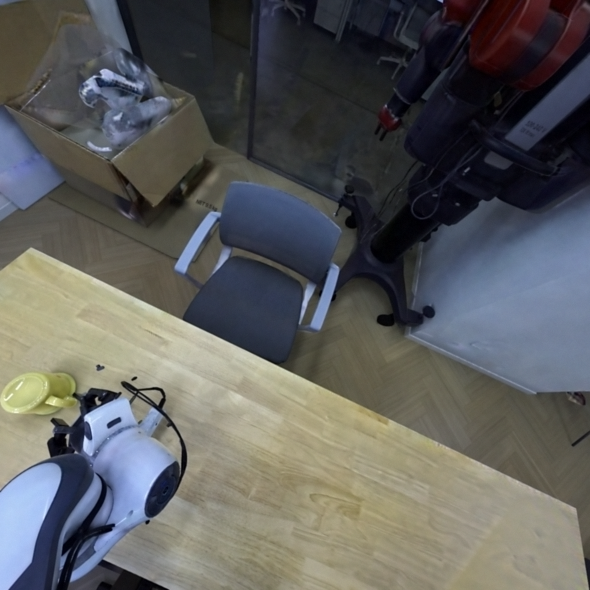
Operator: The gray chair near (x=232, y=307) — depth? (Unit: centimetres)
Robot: 100.6 centimetres
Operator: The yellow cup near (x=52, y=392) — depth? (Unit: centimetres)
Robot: 52.0 centimetres
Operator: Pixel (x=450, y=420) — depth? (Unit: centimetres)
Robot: 149.0 centimetres
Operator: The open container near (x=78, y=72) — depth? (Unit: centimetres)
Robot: 119.4 centimetres
